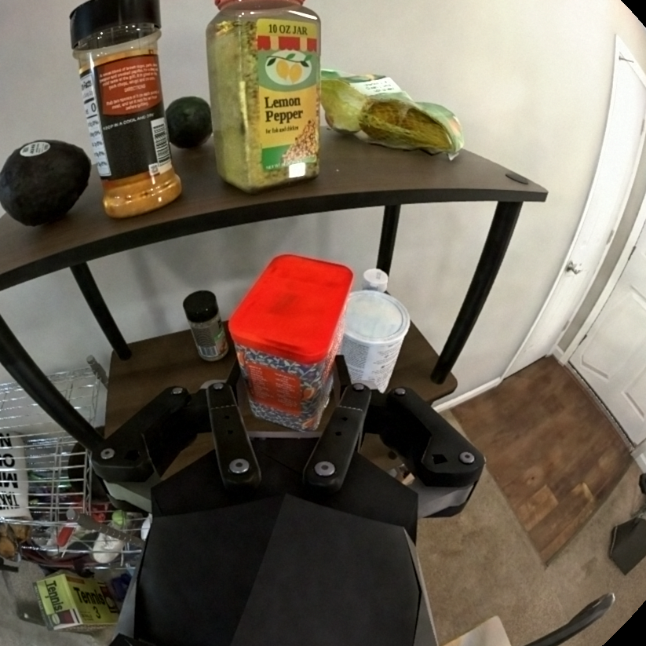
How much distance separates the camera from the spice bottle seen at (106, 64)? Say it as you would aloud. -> Ninety millimetres
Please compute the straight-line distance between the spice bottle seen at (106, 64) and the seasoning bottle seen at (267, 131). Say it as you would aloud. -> One hundred one millimetres
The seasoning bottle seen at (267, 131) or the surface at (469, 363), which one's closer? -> The seasoning bottle seen at (267, 131)
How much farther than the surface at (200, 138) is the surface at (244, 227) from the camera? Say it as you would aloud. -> Three hundred seven millimetres
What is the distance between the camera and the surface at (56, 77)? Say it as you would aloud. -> Two hundred forty-seven millimetres
